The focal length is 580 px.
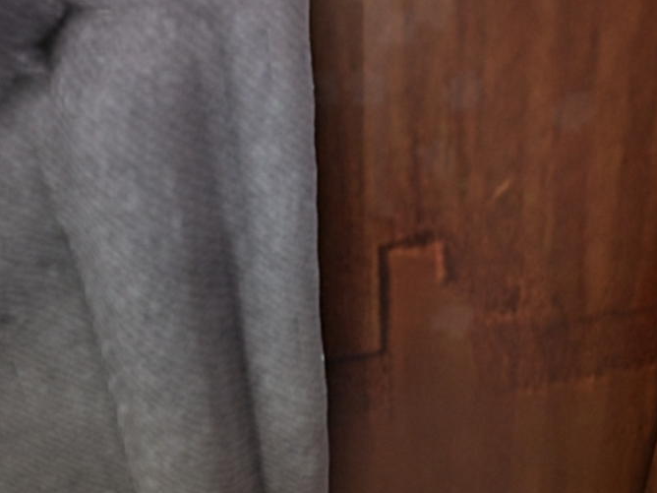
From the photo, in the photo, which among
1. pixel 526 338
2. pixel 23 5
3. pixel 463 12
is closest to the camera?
pixel 23 5

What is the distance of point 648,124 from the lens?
0.10 meters

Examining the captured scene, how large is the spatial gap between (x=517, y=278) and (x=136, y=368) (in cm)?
7.3

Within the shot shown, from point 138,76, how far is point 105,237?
0.75 inches

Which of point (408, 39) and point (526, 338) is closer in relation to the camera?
point (408, 39)

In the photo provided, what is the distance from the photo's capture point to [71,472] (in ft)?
0.30

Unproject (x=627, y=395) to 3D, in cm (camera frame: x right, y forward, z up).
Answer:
(6.7, 13.0, -3.3)

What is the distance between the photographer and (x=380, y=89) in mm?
94

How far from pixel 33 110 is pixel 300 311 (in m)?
0.04

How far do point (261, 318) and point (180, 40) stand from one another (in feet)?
0.13

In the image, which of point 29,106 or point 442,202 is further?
point 442,202

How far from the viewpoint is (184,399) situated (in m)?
0.08

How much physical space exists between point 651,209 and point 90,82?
101mm

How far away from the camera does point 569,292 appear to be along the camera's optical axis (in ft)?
0.38

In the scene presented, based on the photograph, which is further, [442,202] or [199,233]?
[442,202]

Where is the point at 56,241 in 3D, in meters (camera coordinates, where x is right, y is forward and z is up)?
(-0.036, 0.077, 0.001)

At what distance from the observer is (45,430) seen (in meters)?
0.09

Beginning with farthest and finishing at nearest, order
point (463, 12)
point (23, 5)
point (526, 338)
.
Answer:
point (526, 338) > point (463, 12) > point (23, 5)

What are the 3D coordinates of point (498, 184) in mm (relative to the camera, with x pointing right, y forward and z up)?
(30, 104, 11)

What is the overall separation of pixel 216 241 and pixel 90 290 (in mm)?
18

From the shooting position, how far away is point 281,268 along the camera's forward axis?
0.272ft

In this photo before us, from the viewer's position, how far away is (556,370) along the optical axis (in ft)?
0.41

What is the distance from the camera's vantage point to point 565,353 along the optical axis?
0.12 m
